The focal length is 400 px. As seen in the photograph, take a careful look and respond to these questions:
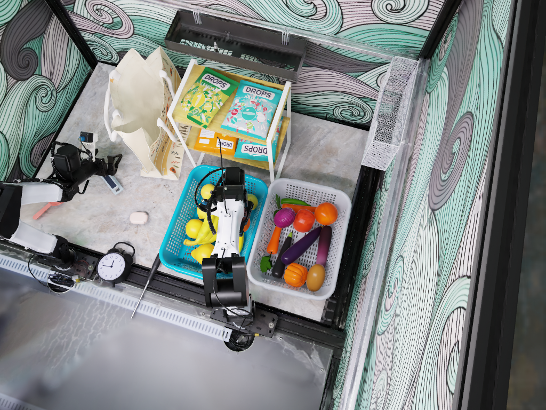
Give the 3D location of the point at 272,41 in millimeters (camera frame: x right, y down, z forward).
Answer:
(-2, -480, 1191)

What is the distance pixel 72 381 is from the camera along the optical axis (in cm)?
121.1

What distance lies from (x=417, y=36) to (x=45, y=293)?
53.09 inches

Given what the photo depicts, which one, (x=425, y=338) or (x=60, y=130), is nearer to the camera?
(x=425, y=338)

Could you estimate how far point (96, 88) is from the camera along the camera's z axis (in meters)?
1.562

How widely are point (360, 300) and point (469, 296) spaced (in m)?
0.844

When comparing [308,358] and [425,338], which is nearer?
[425,338]

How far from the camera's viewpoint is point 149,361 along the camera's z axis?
1225 millimetres

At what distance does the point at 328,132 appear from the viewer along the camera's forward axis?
1.477 m

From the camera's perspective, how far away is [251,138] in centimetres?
109.9

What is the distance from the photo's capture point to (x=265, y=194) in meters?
1.284

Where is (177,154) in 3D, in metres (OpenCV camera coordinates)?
(-0.344, -0.183, 1.452)

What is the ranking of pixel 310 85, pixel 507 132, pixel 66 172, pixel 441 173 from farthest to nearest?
pixel 310 85 > pixel 66 172 > pixel 441 173 > pixel 507 132

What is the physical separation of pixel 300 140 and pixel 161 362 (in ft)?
2.853

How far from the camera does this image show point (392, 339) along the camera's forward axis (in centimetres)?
72.0

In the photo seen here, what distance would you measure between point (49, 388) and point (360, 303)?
3.141 ft

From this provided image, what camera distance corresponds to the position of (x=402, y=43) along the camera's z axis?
1099 millimetres
